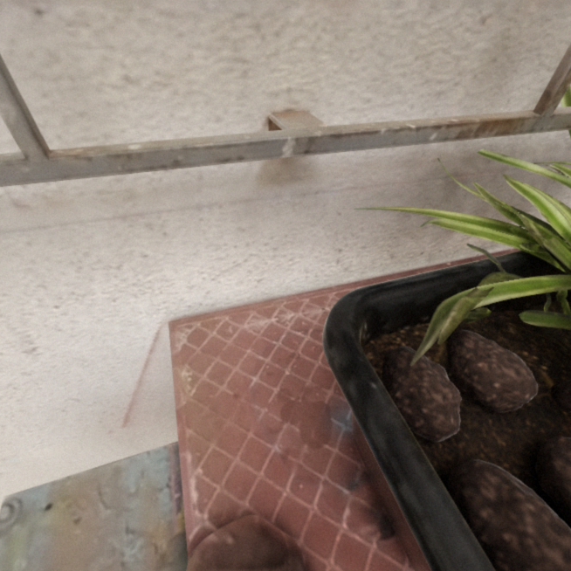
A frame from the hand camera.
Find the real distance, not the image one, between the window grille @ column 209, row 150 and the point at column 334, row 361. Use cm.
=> 13.7
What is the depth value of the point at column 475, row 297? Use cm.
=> 18.1
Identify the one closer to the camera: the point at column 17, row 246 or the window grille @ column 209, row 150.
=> window grille @ column 209, row 150
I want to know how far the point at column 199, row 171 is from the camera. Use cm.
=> 25.6
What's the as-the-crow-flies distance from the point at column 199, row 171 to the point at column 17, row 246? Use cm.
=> 16.9
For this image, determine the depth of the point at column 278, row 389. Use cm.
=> 29.2
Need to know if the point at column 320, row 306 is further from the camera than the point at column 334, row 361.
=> yes
